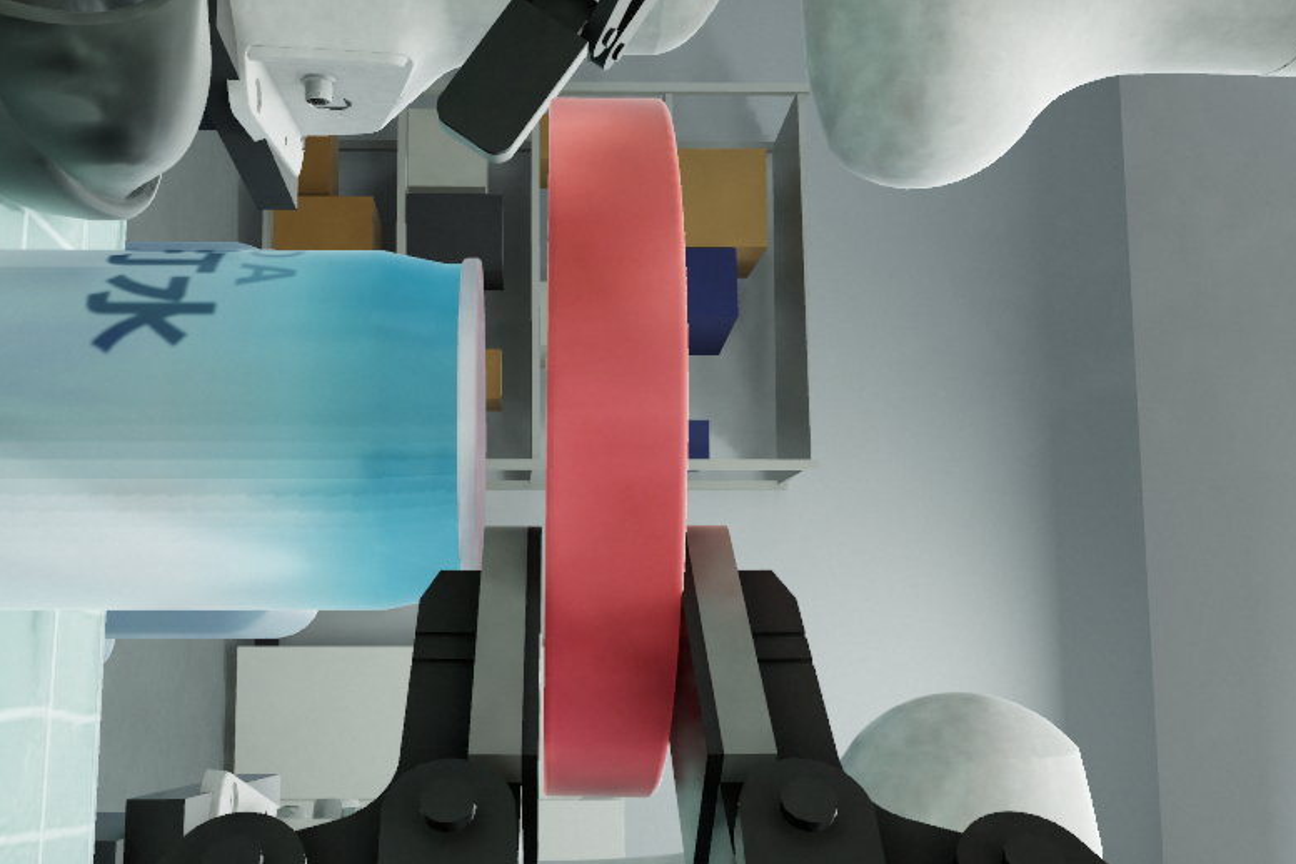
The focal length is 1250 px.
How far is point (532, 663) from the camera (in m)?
0.127
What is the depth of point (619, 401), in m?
0.132
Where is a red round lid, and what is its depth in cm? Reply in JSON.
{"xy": [617, 306], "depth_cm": 13.4}
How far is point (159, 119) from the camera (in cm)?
32.7
